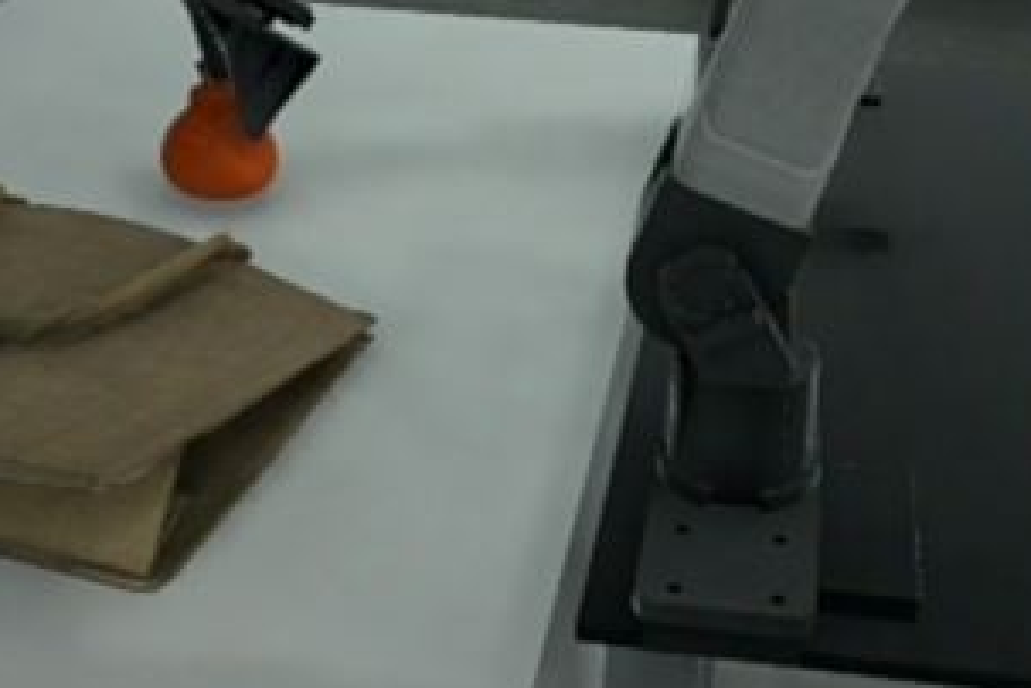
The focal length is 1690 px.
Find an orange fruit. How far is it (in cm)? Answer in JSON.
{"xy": [212, 137], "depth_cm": 118.9}
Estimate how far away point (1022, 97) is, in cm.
127.3
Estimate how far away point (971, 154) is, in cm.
116.5
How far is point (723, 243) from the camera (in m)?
0.649
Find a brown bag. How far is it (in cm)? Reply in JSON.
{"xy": [182, 369], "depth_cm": 91.8}
